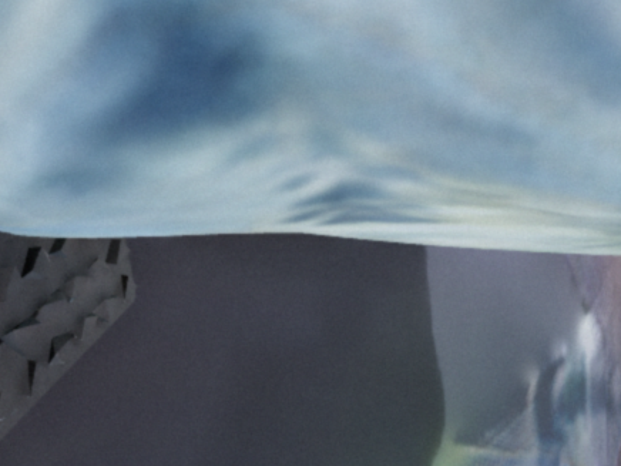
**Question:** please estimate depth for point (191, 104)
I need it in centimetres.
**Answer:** 3.4

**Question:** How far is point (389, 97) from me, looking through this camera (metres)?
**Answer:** 0.032

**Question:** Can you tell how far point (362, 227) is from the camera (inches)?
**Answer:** 2.6

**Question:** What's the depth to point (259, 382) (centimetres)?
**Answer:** 15.4

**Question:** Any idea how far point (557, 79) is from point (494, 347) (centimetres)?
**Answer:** 19.0

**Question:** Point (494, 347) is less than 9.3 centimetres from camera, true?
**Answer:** No

